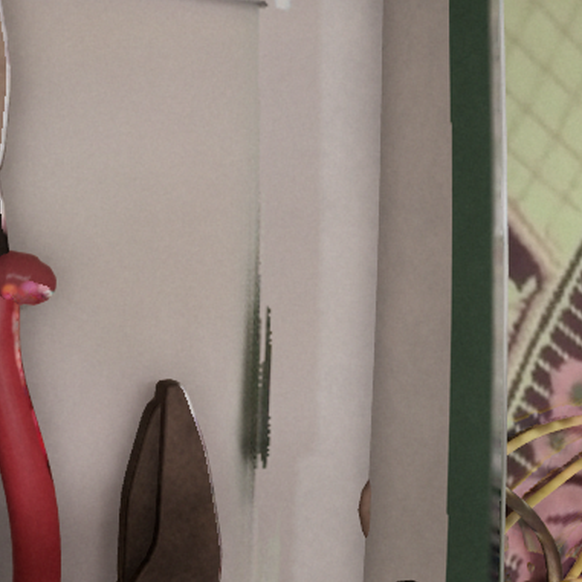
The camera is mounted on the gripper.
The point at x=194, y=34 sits 0.219 m from the camera.
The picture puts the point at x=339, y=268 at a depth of 0.236 m.
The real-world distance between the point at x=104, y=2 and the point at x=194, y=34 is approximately 0.023 m.
